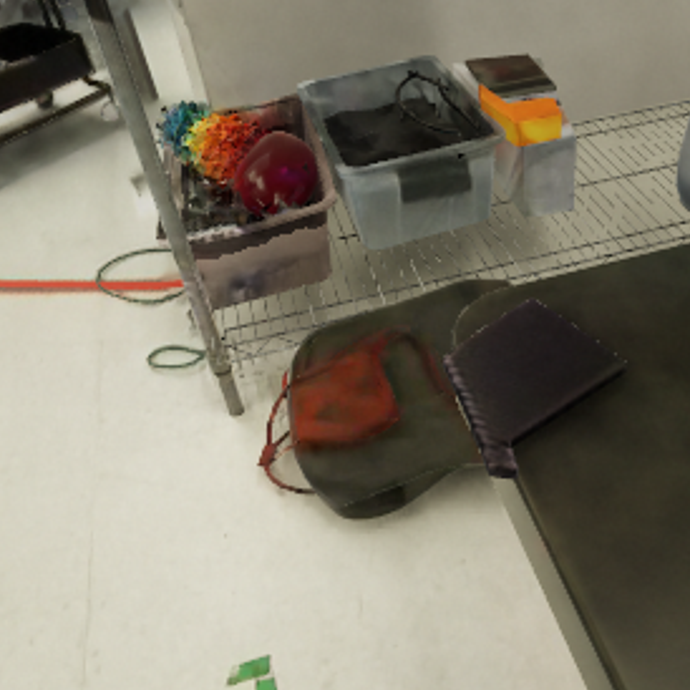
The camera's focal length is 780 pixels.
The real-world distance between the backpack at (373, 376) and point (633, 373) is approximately 0.941 m.
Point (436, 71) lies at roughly 1.452 m from the camera.
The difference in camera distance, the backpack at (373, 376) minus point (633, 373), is 0.940 m.
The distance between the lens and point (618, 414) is 0.134 m.
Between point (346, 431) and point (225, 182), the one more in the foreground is point (346, 431).
